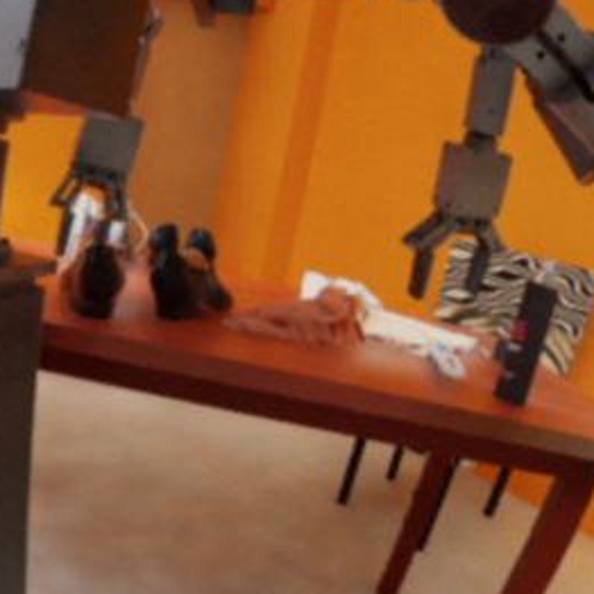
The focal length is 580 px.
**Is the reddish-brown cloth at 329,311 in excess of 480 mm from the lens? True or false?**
true

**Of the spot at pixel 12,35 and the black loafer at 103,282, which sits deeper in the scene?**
the black loafer at 103,282

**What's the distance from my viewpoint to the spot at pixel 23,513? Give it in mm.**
569 mm

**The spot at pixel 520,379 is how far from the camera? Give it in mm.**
762 mm

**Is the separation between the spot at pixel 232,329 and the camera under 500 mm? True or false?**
false

